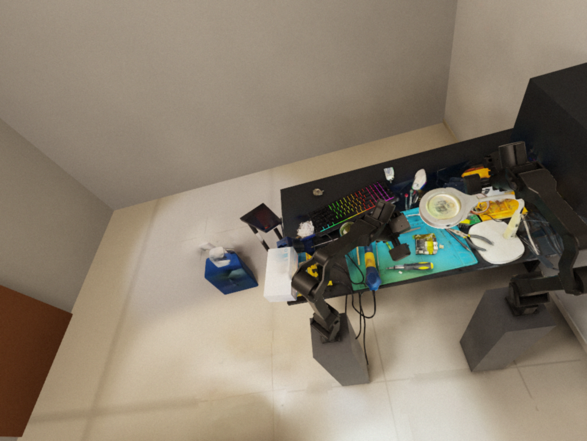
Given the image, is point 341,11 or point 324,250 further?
point 341,11

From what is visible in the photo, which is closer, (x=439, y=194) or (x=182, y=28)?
(x=439, y=194)

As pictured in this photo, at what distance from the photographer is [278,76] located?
207.7 cm

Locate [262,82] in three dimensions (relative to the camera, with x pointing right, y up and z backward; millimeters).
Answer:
(-222, 978, -2103)

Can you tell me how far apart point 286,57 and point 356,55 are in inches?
18.36

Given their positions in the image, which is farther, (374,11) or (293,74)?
(293,74)

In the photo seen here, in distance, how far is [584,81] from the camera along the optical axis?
0.924 metres

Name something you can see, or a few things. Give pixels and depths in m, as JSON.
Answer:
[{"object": "circuit board", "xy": [422, 243], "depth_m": 1.165}, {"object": "white magnifier lamp", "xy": [446, 201], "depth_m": 0.908}, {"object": "white carton", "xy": [281, 286], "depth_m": 1.048}]

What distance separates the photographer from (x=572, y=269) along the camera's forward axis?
62.7cm

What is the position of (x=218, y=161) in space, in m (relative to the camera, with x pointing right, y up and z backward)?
(-0.665, 0.528, -2.636)

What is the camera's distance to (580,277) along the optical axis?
609 millimetres

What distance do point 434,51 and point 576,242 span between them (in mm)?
1859

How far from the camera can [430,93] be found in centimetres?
223.7

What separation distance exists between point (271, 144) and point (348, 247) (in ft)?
6.168

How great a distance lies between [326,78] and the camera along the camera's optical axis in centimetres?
210.4

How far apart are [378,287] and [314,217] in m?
0.426

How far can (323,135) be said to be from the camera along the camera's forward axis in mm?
2483

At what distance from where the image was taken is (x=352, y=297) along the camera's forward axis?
114.1 cm
